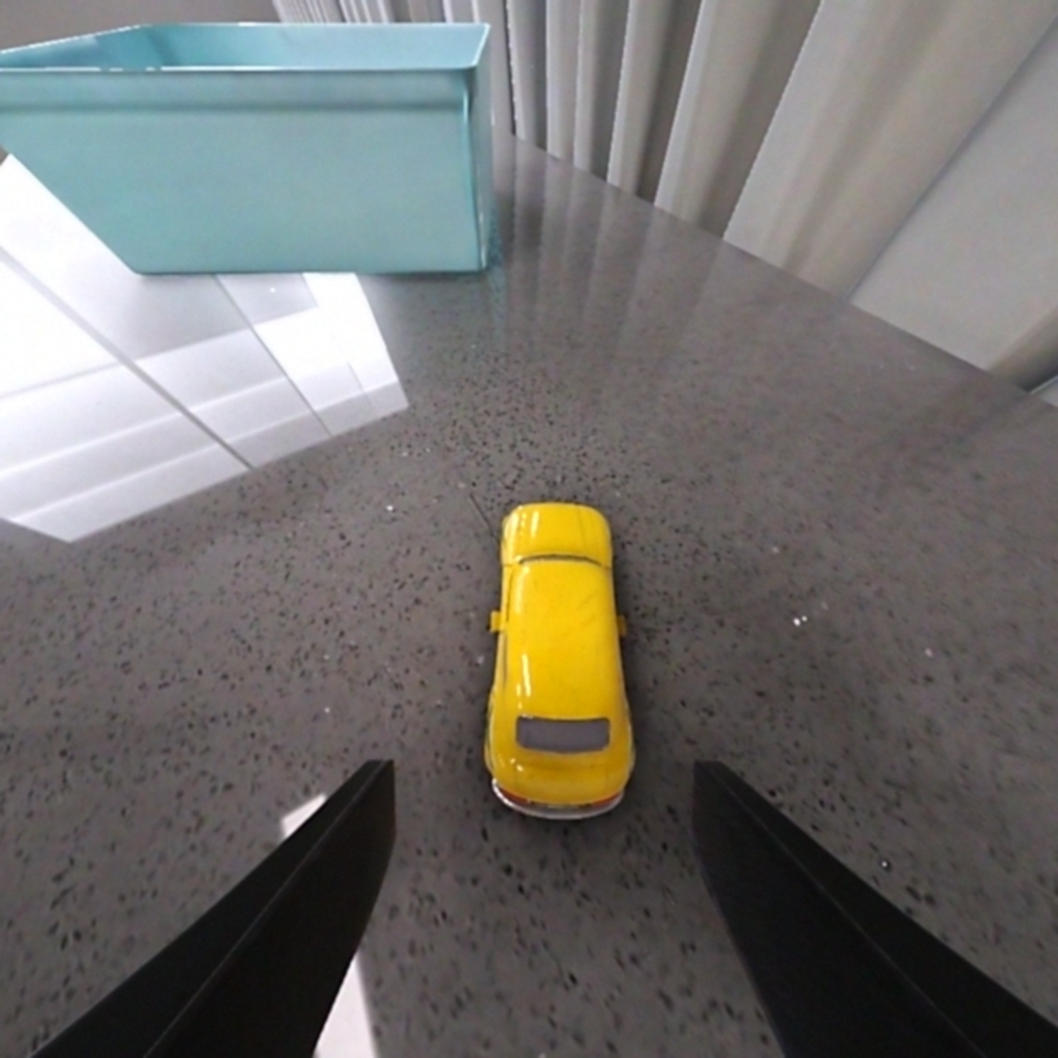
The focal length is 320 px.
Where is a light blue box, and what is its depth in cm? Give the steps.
Pixel: (358, 152)
Edge pixels: (6, 151), (492, 146)
Size in pixels = sqrt((492 - 6)^2 + (151 - 146)^2) = 486 px
Real size ≈ 31.0 cm
Depth = focal length * real size / size in pixels = 320 * 31.0 / 486 = 20.4 cm
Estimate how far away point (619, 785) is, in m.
0.088
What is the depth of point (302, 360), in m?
0.216
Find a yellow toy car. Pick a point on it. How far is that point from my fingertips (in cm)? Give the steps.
Where the fingertips would meet: pixel (542, 794), depth ≈ 7.5 cm
Yellow toy car: pixel (548, 550), depth ≈ 11.7 cm
Forward = object depth - fingertip depth = 11.7 - 7.5 = 4.2 cm
Right of the fingertips ≈ 0.4 cm
Down from the fingertips ≈ -5.5 cm
Distance = sqrt(forward^2 + right^2 + down^2) = sqrt(4.2^2 + 0.4^2 + (-5.5)^2) = 6.9 cm
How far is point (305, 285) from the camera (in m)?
0.265
